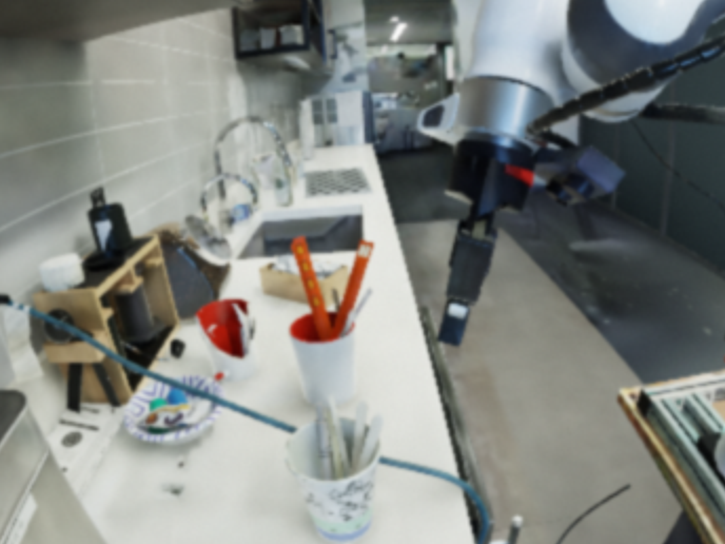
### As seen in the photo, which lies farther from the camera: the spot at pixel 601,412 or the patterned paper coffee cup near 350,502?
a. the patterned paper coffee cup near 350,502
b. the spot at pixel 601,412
b. the spot at pixel 601,412

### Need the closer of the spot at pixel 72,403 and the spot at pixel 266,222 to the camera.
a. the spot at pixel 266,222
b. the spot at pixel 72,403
b. the spot at pixel 72,403

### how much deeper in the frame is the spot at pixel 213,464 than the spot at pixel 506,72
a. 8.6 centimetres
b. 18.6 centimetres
b. 18.6 centimetres

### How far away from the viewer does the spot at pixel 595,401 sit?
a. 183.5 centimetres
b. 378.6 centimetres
a. 183.5 centimetres

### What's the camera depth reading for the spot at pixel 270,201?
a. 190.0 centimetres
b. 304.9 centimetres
a. 190.0 centimetres

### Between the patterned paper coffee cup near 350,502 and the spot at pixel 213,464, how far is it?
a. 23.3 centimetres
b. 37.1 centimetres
a. 23.3 centimetres

